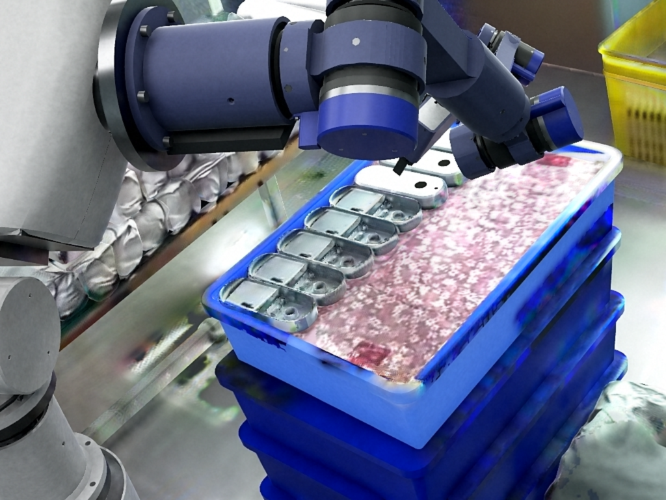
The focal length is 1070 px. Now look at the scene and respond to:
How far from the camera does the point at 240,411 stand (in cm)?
236.2

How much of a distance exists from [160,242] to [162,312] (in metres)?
1.086

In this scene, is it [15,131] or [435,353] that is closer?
[15,131]

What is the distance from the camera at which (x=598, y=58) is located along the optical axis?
310.0 centimetres

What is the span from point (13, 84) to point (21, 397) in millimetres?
297

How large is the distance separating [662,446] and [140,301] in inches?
55.40

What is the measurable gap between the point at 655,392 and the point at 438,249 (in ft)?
1.681

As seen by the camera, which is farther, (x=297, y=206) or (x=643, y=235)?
(x=297, y=206)

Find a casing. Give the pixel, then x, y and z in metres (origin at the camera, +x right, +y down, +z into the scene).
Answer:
(329, 247), at (-0.006, -0.005, 1.775)

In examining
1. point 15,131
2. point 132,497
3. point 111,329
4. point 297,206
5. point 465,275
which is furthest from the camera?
point 297,206

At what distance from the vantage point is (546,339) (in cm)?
177.2

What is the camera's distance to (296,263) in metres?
1.730

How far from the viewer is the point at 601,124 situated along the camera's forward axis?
2.939 meters

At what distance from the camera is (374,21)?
0.871 m

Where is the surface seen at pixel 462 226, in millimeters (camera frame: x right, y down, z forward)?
(210, -38, 1750)

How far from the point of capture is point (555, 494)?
73.20 inches

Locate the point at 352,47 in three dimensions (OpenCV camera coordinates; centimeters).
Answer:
(1.6, -16.3, 86.9)

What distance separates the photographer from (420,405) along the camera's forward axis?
1.514 metres
